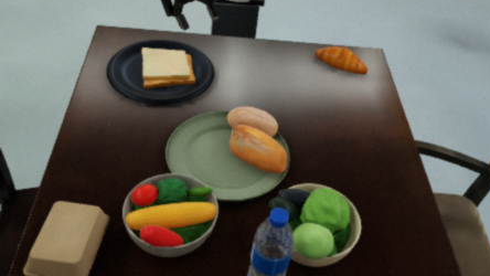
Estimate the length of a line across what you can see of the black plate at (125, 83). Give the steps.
Real size ≈ 26.4 cm
Edge pixels: (105, 72), (215, 72)
Size in the image = 215 - 105 = 110 px
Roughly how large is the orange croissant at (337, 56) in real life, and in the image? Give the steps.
Real size ≈ 14.4 cm
Edge pixels: (316, 50), (366, 66)
Size in the image = √((366 - 316)² + (66 - 50)²) = 52 px
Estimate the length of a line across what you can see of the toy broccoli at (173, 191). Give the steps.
Real size ≈ 5.1 cm
Edge pixels: (158, 191), (186, 191)
Size in the image = 186 - 158 = 28 px
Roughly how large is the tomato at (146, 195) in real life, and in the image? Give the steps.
Real size ≈ 4.6 cm
Edge pixels: (131, 195), (157, 195)
Size in the image = 157 - 131 = 26 px
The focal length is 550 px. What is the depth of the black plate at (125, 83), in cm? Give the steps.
Distance from the camera = focal length × real size / size in the image = 550 × 26.4 / 110 = 132.0 cm
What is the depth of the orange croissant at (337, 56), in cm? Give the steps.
Distance from the camera = focal length × real size / size in the image = 550 × 14.4 / 52 = 152.3 cm
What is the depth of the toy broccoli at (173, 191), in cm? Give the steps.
Distance from the camera = focal length × real size / size in the image = 550 × 5.1 / 28 = 100.2 cm
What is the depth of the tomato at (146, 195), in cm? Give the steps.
Distance from the camera = focal length × real size / size in the image = 550 × 4.6 / 26 = 97.3 cm
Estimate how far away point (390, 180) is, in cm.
120.7
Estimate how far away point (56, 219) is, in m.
0.928
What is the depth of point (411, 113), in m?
2.622
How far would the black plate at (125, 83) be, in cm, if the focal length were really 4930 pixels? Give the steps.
Distance from the camera = focal length × real size / size in the image = 4930 × 26.4 / 110 = 1183.2 cm
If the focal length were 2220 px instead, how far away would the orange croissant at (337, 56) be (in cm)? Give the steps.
Distance from the camera = focal length × real size / size in the image = 2220 × 14.4 / 52 = 614.8 cm
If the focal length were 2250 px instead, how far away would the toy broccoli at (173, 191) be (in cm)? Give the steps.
Distance from the camera = focal length × real size / size in the image = 2250 × 5.1 / 28 = 409.8 cm
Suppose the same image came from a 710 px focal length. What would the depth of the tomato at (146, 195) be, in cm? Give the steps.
Distance from the camera = focal length × real size / size in the image = 710 × 4.6 / 26 = 125.6 cm
